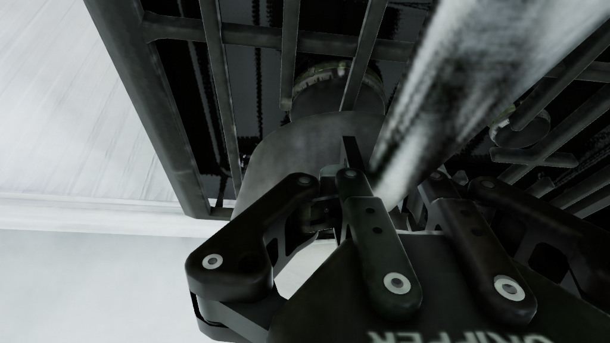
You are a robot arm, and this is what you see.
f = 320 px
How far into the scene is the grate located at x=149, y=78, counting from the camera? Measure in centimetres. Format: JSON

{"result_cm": 23.7}

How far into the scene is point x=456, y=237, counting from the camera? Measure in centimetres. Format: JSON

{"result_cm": 8.8}

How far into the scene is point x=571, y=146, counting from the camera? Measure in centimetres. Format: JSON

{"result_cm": 40.9}

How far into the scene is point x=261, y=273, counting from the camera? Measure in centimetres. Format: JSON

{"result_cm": 8.0}

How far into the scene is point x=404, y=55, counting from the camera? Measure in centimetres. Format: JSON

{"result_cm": 22.0}

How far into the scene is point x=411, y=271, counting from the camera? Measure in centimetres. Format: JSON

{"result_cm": 7.6}

